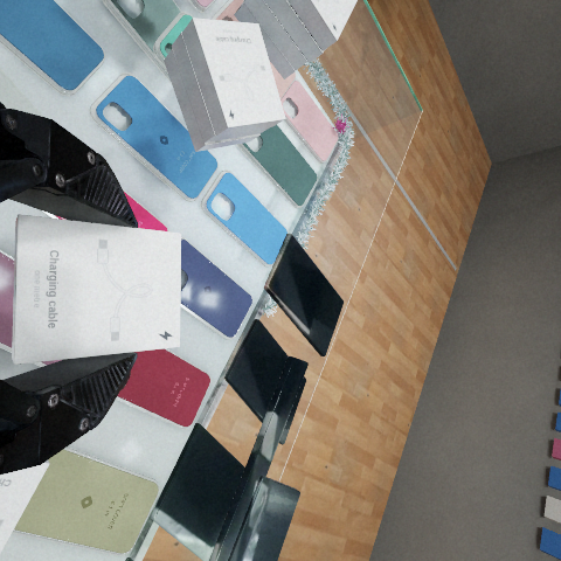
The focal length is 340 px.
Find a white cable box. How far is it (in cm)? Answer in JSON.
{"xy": [63, 290], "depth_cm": 16.3}
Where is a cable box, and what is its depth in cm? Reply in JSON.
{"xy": [276, 29], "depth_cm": 33.8}
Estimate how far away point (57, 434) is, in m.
0.122
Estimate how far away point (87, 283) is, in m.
0.170
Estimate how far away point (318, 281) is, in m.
0.379
